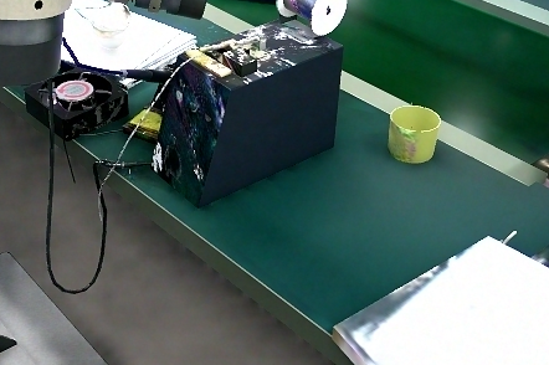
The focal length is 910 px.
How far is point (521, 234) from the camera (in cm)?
115.6
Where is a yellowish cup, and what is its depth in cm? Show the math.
Location: (414, 135)
Endpoints: (405, 162), (418, 105)
Span in pixels = √((418 − 405)² + (162 − 105)²) = 58 px
True span ≈ 8.8 cm
Distance = focal length × true span ÷ span in pixels = 910 × 8.8 ÷ 58 = 138.1 cm
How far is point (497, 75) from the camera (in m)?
1.525
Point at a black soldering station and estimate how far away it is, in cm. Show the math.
Location: (232, 152)
Endpoints: (169, 184), (330, 38)
Span in pixels = √((330 − 169)² + (184 − 38)²) = 217 px
True span ≈ 29.7 cm
Distance = focal length × true span ÷ span in pixels = 910 × 29.7 ÷ 217 = 124.5 cm
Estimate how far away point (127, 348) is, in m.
2.018
